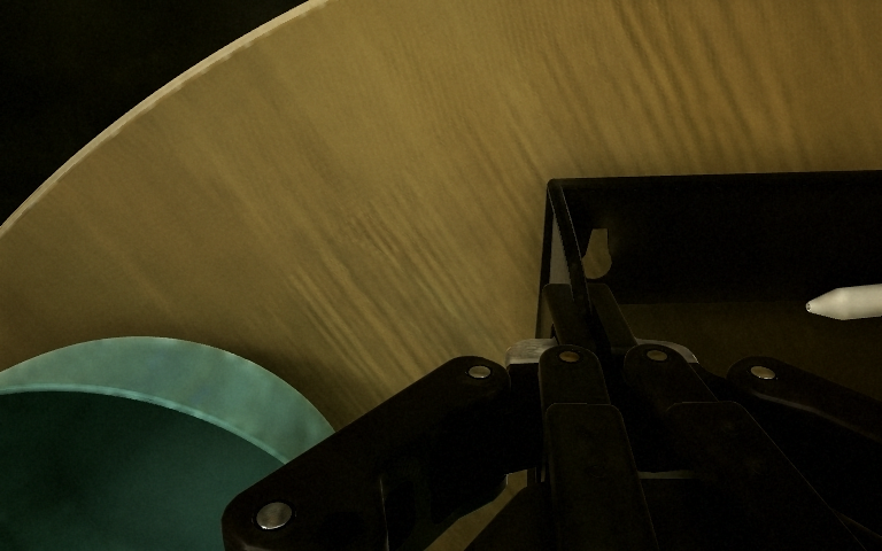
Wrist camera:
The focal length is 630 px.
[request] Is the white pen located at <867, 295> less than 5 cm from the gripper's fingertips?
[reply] No
